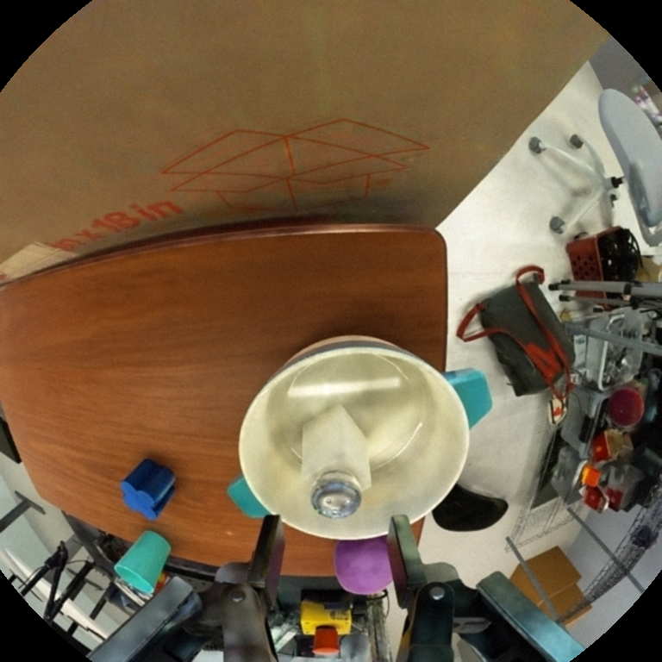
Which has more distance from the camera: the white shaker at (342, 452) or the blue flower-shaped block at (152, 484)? The blue flower-shaped block
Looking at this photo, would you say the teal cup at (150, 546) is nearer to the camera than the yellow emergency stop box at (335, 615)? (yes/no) Yes
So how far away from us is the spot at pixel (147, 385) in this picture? 191 mm
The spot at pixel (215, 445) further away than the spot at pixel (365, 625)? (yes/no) No
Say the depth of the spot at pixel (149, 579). 160 mm
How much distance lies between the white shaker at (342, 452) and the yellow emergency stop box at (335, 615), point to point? 351 mm
